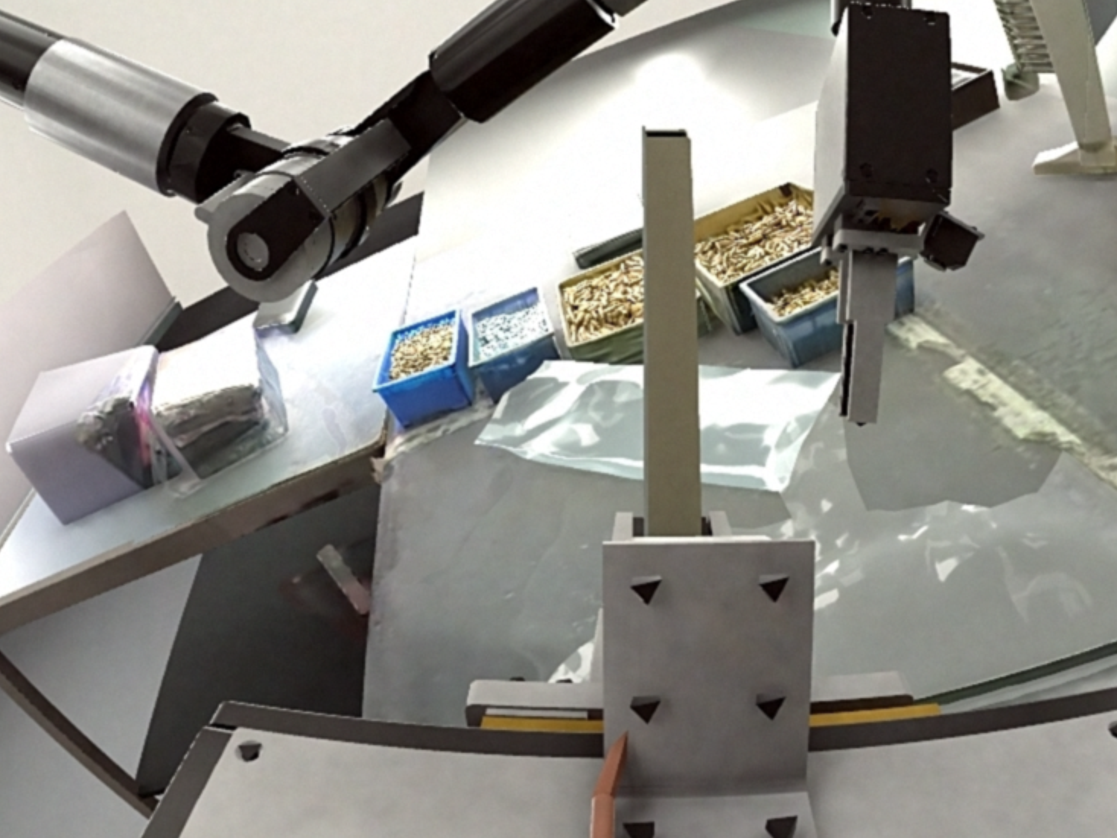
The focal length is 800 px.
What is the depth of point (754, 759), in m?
0.096
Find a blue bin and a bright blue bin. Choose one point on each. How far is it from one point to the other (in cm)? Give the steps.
Blue bin: pixel (509, 368), depth ≈ 80.1 cm
Bright blue bin: pixel (408, 394), depth ≈ 82.2 cm
Gap in the image plane ≈ 11.5 cm
Depth gap = 82.2 − 80.1 = 2.1 cm
Straight-line distance = √(gap in the image plane² + depth gap²) = √(11.5² + 2.1²) = 11.7 cm
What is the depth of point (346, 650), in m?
1.203
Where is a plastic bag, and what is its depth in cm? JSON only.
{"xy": [566, 399], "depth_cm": 71.3}
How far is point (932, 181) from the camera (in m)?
0.295
